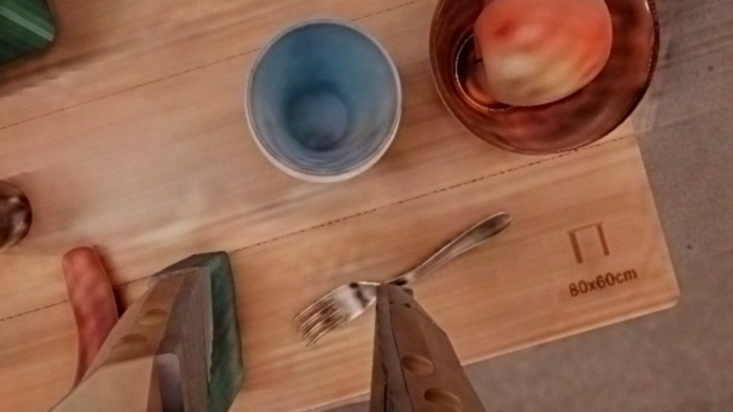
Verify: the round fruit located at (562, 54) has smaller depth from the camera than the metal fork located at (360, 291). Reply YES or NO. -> YES
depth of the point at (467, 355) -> Depth: 12.6 inches.
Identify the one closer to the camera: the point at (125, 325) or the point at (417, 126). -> That's the point at (125, 325).
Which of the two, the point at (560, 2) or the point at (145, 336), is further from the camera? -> It's the point at (560, 2).
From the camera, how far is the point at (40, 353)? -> It's 9.9 inches away.
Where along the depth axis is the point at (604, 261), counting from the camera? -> Maybe 13.2 inches.
